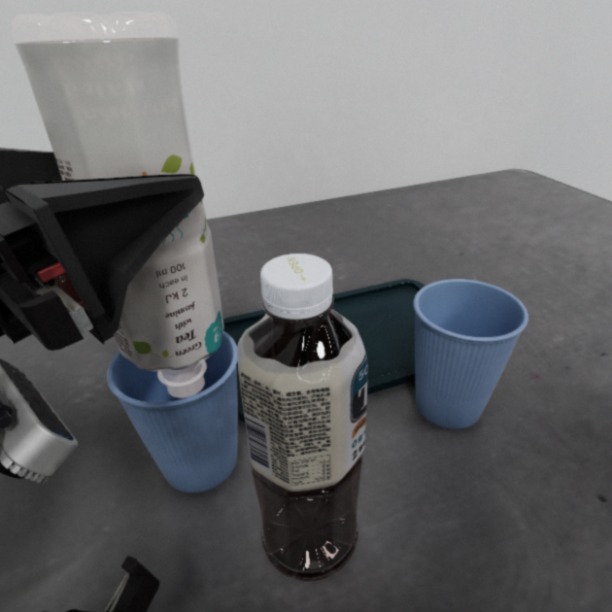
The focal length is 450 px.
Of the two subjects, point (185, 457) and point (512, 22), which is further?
point (512, 22)

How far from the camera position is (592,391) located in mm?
407

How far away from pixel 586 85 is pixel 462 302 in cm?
83.9

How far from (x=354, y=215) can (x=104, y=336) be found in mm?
638

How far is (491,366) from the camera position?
12.78 inches

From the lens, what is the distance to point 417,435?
0.373 m

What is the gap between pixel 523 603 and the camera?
262mm

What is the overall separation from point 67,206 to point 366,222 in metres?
0.623

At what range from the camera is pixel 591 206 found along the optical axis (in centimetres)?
77.7

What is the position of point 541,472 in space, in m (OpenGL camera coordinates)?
(0.182, -0.129, -0.338)

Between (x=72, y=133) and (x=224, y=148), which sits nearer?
(x=72, y=133)

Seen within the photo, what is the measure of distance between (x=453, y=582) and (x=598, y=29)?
41.04 inches

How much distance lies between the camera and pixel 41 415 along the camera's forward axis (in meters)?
0.204

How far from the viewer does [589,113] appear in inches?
38.02

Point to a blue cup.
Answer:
(462, 342)

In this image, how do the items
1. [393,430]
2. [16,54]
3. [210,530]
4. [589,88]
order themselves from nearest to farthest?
[210,530], [393,430], [16,54], [589,88]

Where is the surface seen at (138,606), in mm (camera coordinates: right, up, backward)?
(-73, -131, -194)

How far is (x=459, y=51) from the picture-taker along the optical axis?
2.597ft
